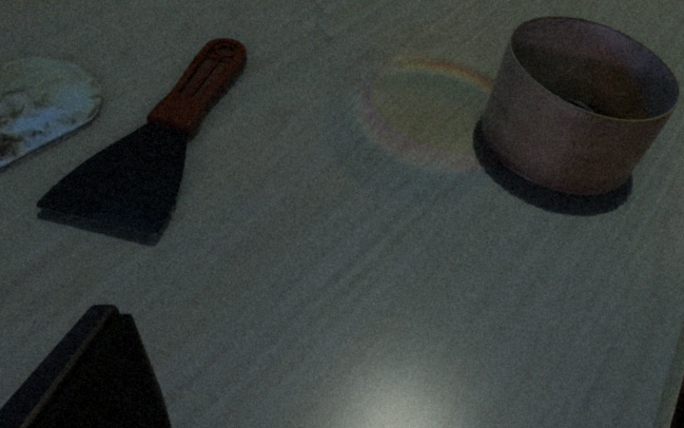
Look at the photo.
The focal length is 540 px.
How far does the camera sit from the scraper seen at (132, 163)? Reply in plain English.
The estimated depth of the scraper seen at (132, 163) from the camera is 0.312 meters.

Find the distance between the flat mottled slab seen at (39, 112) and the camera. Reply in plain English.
The depth at the flat mottled slab seen at (39, 112) is 0.338 meters.

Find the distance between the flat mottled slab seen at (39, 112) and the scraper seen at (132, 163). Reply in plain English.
The distance of the flat mottled slab seen at (39, 112) from the scraper seen at (132, 163) is about 0.072 meters.

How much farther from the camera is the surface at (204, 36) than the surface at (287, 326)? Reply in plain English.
The distance from the camera to the surface at (204, 36) exceeds that to the surface at (287, 326) by 0.157 meters.

